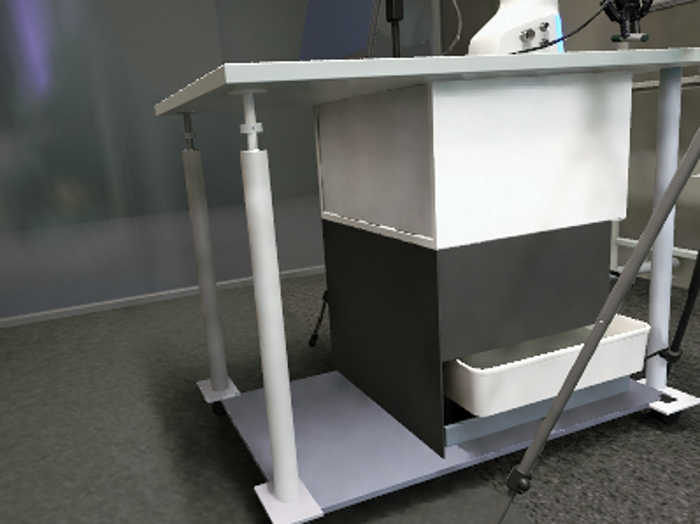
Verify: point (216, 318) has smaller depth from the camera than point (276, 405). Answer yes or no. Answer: no
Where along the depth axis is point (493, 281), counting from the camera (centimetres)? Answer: 101.7 centimeters
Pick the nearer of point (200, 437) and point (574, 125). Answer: point (574, 125)
